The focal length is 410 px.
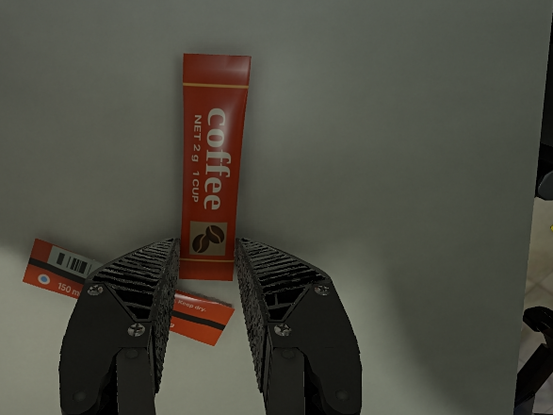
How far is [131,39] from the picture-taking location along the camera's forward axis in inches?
5.63

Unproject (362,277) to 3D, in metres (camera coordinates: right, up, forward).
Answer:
(0.038, -0.033, 0.203)

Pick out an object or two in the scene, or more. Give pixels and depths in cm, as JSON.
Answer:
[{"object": "coffee sachet", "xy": [217, 142], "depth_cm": 15.8}]

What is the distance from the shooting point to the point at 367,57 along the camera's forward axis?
6.39 inches

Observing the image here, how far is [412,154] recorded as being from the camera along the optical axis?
182mm

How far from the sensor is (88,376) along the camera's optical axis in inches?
3.56

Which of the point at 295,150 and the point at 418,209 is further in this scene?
the point at 418,209

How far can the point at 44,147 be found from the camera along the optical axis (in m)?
0.152

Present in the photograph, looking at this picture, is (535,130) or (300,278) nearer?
(300,278)

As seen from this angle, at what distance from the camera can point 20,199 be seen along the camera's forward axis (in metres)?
0.158

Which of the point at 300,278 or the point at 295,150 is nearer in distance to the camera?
the point at 300,278

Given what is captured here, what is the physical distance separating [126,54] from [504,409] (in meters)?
0.272

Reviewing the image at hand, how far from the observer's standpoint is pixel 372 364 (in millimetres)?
227

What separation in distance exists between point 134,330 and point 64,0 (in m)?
0.117

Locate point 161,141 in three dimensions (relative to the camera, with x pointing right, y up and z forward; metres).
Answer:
(-0.048, 0.027, 0.160)

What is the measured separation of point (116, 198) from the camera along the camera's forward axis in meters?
0.166

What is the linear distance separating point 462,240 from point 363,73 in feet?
0.301

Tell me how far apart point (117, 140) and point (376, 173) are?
0.359 ft
